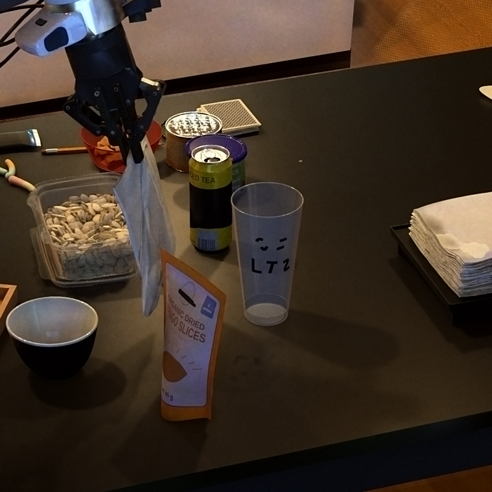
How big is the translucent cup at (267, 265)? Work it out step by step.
Physical size: about 18.7 cm
Edge pixels: (267, 182), (267, 325)
Size in the image = 325 - 182 = 143 px
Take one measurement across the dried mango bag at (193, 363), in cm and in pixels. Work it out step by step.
Physical size: about 18.9 cm
Edge pixels: (193, 268), (194, 418)
Size in the image = sqrt((194 - 193)^2 + (418 - 268)^2) = 150 px
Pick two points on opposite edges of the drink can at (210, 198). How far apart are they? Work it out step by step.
Physical size: about 15.0 cm
Edge pixels: (210, 145), (210, 254)
Size in the image = 254 - 145 = 109 px
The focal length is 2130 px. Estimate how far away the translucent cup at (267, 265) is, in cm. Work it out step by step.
Distance = focal length * physical size / size in the image = 2130 * 18.7 / 143 = 278.5 cm
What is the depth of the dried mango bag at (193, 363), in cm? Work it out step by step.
Distance = focal length * physical size / size in the image = 2130 * 18.9 / 150 = 268.4 cm
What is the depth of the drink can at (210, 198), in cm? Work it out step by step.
Distance = focal length * physical size / size in the image = 2130 * 15.0 / 109 = 293.1 cm
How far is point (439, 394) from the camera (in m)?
2.638
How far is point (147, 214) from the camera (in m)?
2.648
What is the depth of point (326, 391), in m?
2.645
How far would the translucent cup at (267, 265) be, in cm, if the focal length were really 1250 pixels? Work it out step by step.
Distance = focal length * physical size / size in the image = 1250 * 18.7 / 143 = 163.5 cm
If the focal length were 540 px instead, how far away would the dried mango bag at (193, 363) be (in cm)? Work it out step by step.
Distance = focal length * physical size / size in the image = 540 * 18.9 / 150 = 68.0 cm
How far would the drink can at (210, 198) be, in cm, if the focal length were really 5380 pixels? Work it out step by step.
Distance = focal length * physical size / size in the image = 5380 * 15.0 / 109 = 740.4 cm
